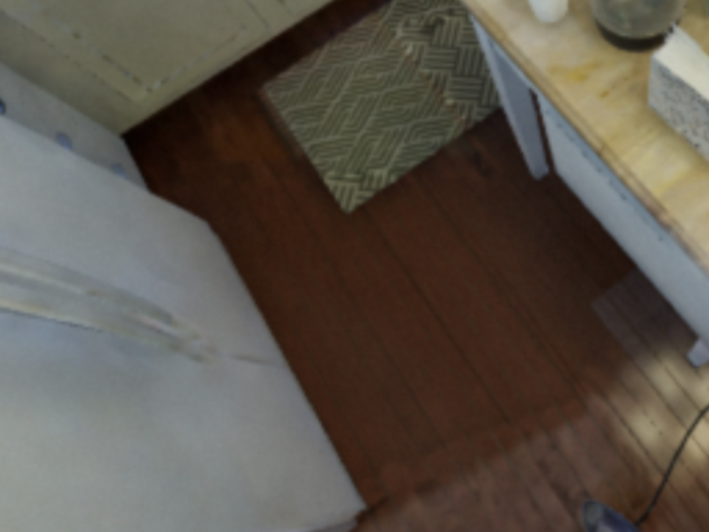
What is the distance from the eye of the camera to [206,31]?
2158mm

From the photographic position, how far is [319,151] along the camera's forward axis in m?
2.177

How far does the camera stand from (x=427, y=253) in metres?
1.969

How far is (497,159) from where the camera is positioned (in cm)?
196.3

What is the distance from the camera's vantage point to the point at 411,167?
2.051 meters

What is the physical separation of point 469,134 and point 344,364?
0.749 m

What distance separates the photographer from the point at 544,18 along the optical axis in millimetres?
1015

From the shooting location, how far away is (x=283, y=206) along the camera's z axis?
2.176 metres

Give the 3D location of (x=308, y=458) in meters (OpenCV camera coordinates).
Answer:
(-0.071, 0.414, 1.699)

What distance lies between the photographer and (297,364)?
79.77 inches

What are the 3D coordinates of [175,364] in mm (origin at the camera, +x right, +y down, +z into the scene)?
(-305, 164, 1465)

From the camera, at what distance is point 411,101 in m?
2.112

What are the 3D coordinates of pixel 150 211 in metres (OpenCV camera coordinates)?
(-0.462, -0.155, 1.836)
